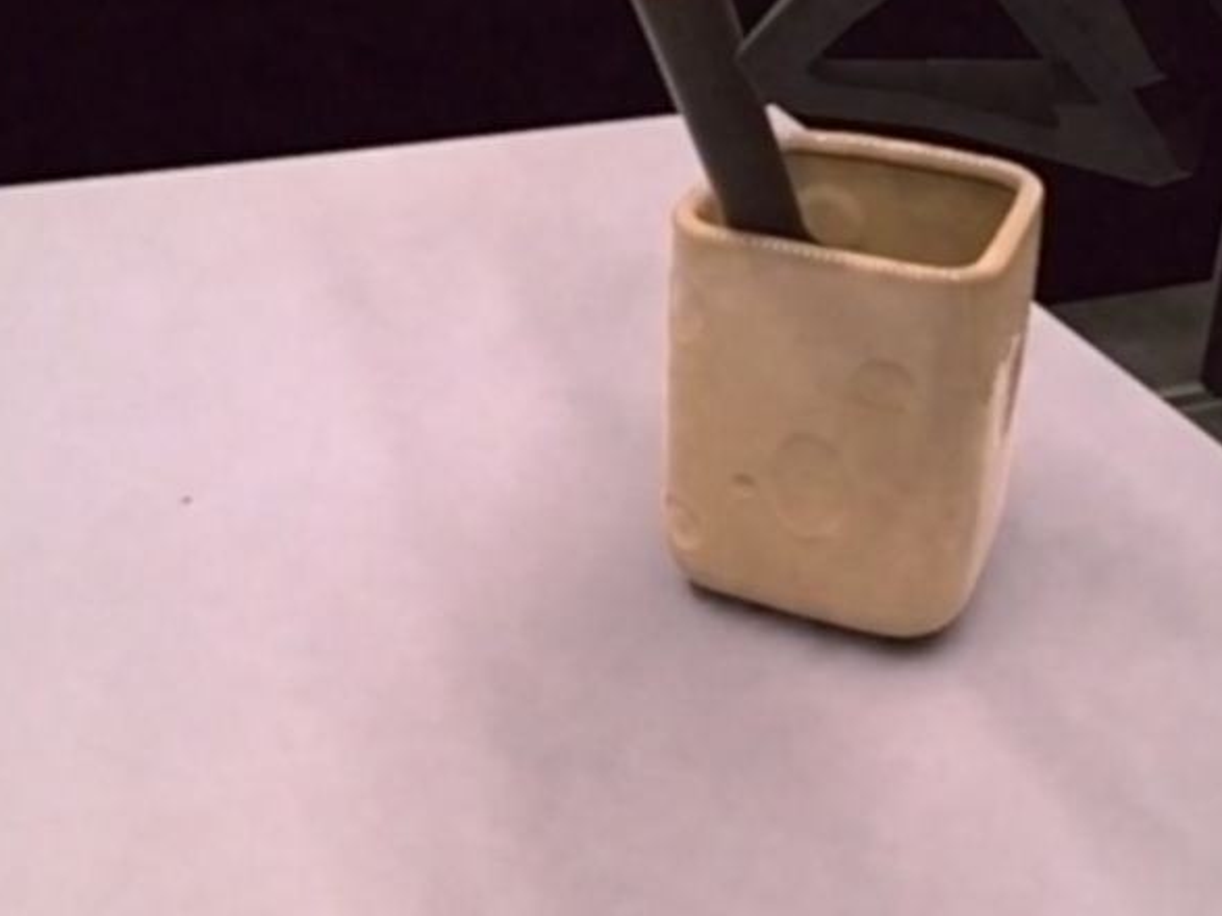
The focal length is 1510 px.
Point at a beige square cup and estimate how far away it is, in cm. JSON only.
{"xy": [869, 504], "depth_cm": 36.8}
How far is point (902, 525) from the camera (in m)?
0.368
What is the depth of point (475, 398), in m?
0.510
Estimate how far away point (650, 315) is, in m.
0.569
